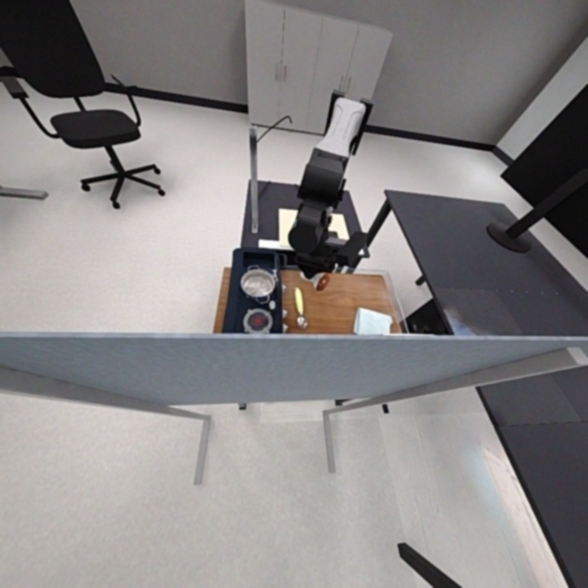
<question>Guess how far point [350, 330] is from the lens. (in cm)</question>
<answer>66.0cm</answer>
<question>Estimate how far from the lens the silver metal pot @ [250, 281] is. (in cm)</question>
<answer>64.6cm</answer>
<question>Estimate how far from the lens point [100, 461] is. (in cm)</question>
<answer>90.9cm</answer>
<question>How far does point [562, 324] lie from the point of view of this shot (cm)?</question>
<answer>73.5cm</answer>
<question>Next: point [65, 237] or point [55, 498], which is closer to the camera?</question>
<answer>Point [55, 498]</answer>
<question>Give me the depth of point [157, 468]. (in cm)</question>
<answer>92.3cm</answer>
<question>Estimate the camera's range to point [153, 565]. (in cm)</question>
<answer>77.9cm</answer>
